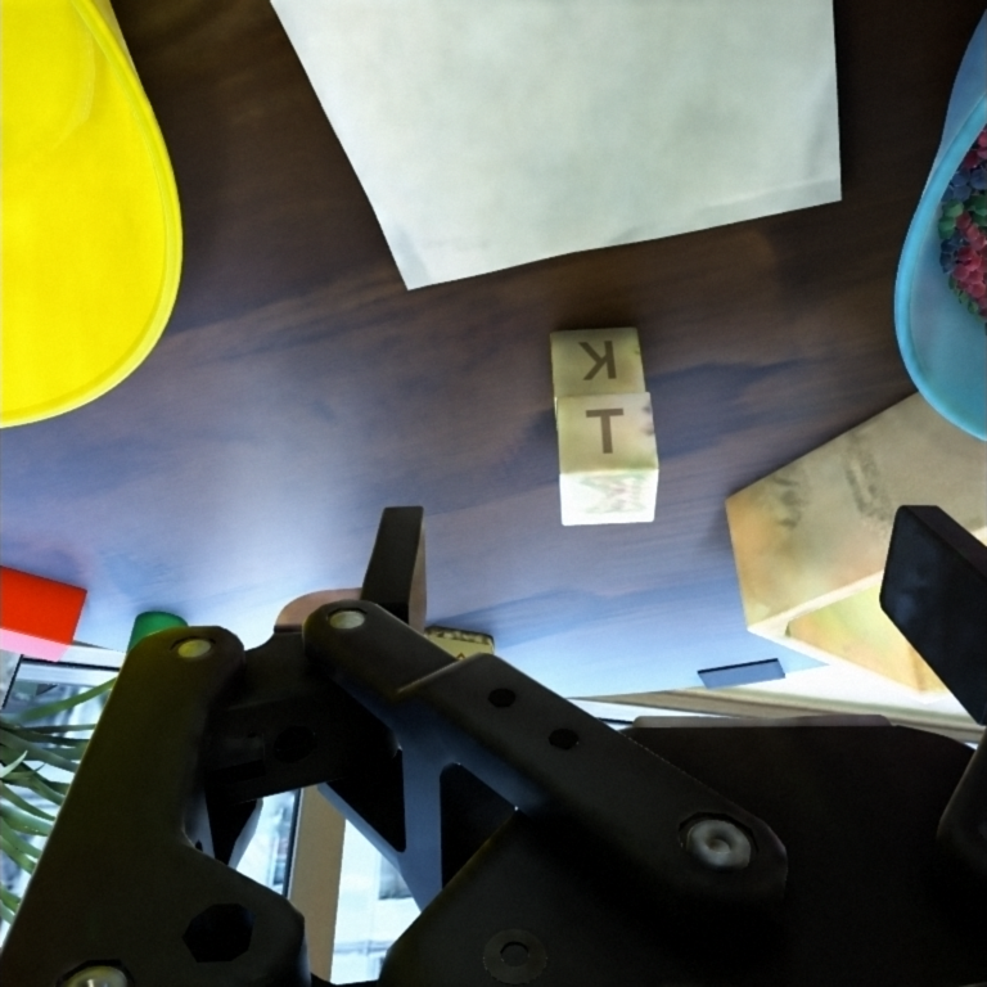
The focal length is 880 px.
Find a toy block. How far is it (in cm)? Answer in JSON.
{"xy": [593, 486], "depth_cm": 26.7}
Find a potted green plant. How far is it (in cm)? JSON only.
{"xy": [16, 752], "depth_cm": 77.4}
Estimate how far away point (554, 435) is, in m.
0.345
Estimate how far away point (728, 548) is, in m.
0.415
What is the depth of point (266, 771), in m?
0.112
